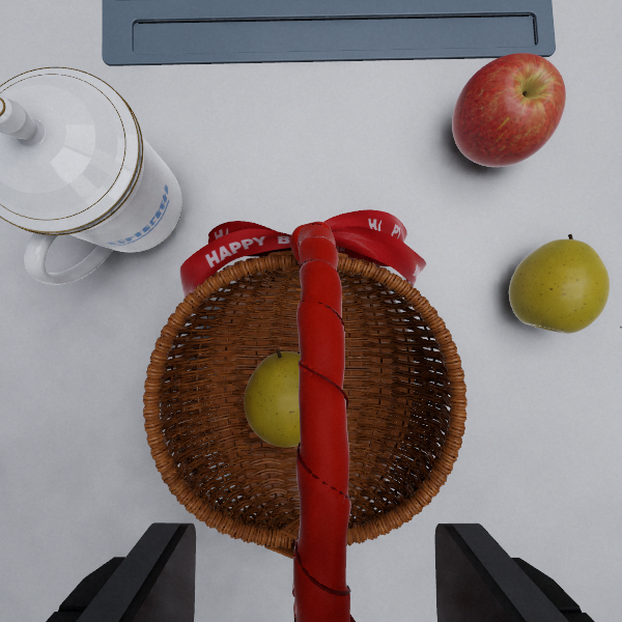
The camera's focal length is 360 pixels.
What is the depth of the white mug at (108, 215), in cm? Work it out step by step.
Real span ≈ 10.2 cm
Opposite edges: (58, 284), (155, 152)
Span in the image = √((155 − 58)² + (284 − 152)²) = 164 px
Distance = focal length × real span ÷ span in the image = 360 × 10.2 ÷ 164 = 22.4 cm
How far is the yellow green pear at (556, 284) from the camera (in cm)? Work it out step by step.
Real span ≈ 6.2 cm
Opposite edges: (534, 250), (585, 327)
Span in the image = √((585 − 534)² + (327 − 250)²) = 92 px
Distance = focal length × real span ÷ span in the image = 360 × 6.2 ÷ 92 = 24.3 cm
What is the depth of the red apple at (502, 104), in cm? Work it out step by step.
Real span ≈ 6.8 cm
Opposite edges: (473, 75), (544, 145)
Span in the image = √((544 − 473)² + (145 − 75)²) = 100 px
Distance = focal length × real span ÷ span in the image = 360 × 6.8 ÷ 100 = 24.5 cm
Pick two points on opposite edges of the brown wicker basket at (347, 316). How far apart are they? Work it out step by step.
Real span ≈ 16.3 cm
Opposite edges: (156, 467), (462, 441)
Span in the image = √((462 − 156)² + (467 − 441)²) = 307 px
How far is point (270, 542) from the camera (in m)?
0.196
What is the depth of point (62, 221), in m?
0.187
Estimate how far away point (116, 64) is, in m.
0.298
